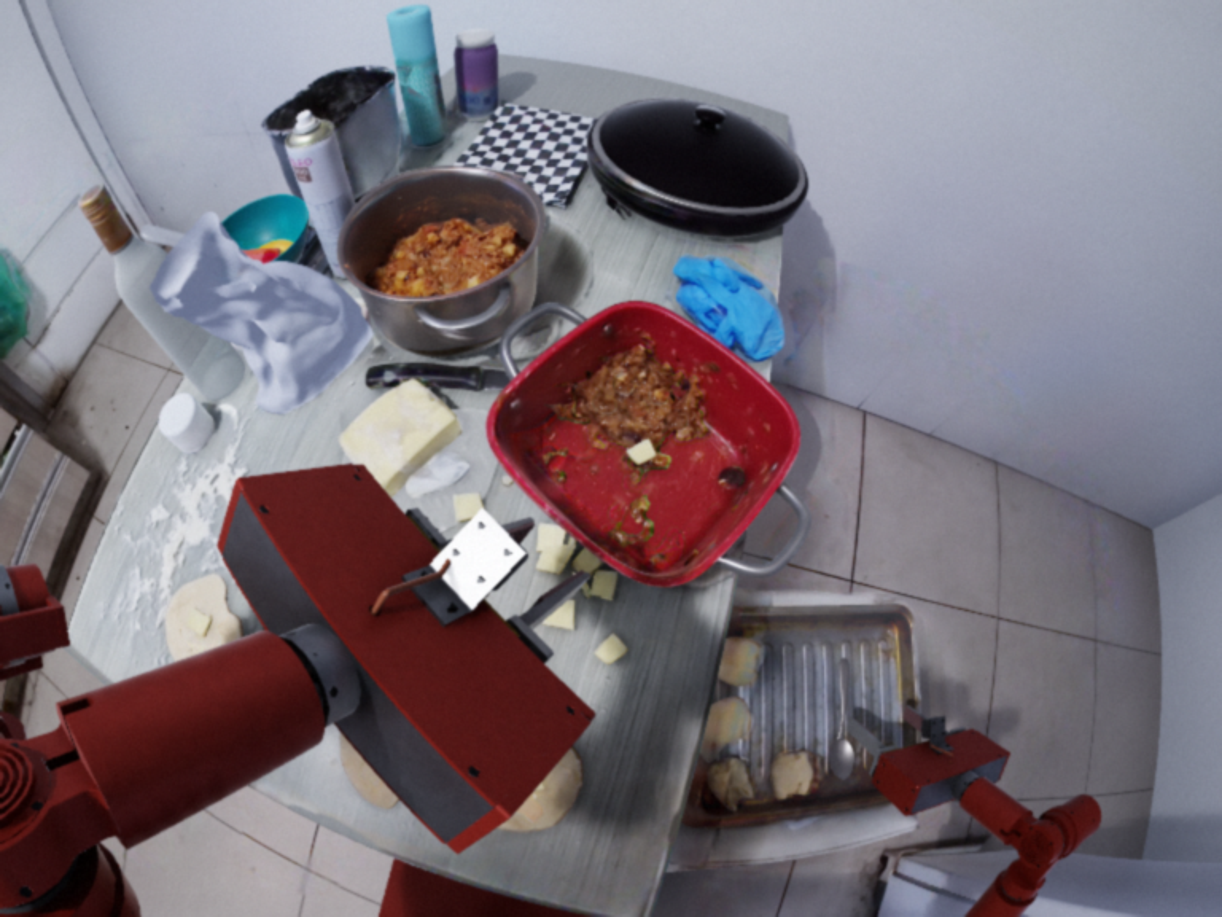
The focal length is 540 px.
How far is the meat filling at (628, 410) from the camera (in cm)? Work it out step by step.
Actual size ≈ 12.2 cm
Edge pixels: (596, 447), (668, 365)
Size in pixels = √((668 - 596)² + (447 - 365)²) = 109 px
Distance from the camera = focal length × actual size / size in pixels = 540 × 12.2 / 109 = 60.4 cm
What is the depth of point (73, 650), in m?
0.400
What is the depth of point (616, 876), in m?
0.400
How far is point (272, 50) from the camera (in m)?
1.010
